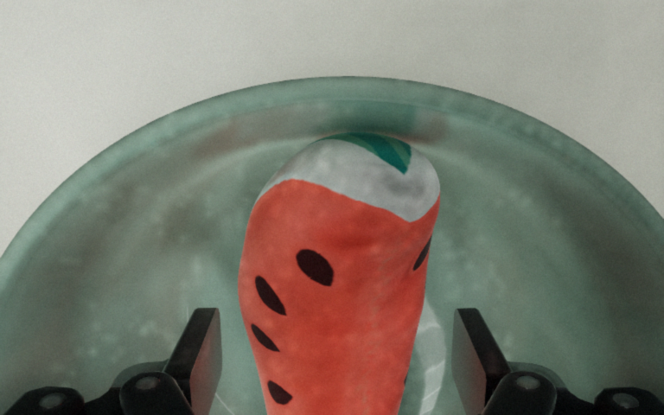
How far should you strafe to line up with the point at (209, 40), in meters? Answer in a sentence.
Compared with the fingertips, the point at (209, 40) sits off to the side by 0.040 m to the left.
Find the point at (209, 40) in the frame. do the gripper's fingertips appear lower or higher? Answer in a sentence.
The gripper's fingertips are lower in the frame.
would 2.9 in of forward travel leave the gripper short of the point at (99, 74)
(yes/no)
No
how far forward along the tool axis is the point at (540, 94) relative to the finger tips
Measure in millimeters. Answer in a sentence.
Ignoring sideways offset, the point at (540, 94) is ahead of the fingertips along the tool axis by 34 mm.
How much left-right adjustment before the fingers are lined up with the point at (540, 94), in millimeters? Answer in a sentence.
Seen from the wrist camera, the point at (540, 94) is offset from the fingertips by 67 mm to the right.
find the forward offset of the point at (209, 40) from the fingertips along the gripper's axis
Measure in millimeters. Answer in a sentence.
Along where the gripper points, the separation between its tips and the point at (209, 40) is 33 mm.
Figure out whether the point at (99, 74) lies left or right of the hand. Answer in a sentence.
Compared with the jaws, the point at (99, 74) is off to the left.
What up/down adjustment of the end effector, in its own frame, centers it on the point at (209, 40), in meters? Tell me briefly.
Move 0.083 m up.
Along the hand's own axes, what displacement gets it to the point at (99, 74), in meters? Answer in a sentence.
It's 0.077 m to the left, 0.072 m up and 0.033 m forward.
